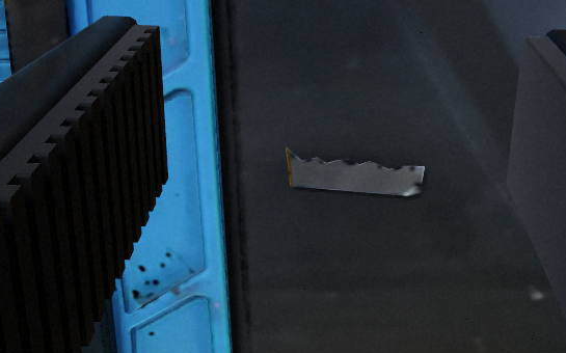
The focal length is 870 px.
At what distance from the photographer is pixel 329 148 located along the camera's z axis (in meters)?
0.256

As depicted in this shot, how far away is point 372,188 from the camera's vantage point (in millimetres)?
258

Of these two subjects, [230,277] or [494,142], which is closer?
[494,142]

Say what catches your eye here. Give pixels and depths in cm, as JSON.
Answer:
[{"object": "metal blade", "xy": [313, 171], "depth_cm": 25.7}]

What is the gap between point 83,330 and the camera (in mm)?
79

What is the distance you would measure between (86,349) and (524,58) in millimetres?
201

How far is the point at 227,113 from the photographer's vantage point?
0.834 ft

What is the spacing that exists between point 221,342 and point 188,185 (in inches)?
2.09

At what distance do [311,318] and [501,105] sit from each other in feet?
0.295

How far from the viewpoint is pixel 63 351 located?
72 mm

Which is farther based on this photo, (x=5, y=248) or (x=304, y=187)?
(x=304, y=187)

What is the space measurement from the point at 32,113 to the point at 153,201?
0.110 ft

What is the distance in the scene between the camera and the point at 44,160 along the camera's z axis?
68 mm

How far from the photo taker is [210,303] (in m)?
0.271

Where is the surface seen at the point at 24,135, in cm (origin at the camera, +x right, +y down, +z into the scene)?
(-2.1, -0.3, 7.2)

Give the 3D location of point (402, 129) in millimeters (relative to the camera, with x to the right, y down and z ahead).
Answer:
(35, -14, 253)

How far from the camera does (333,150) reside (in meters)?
0.256

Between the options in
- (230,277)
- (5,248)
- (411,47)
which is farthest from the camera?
(230,277)
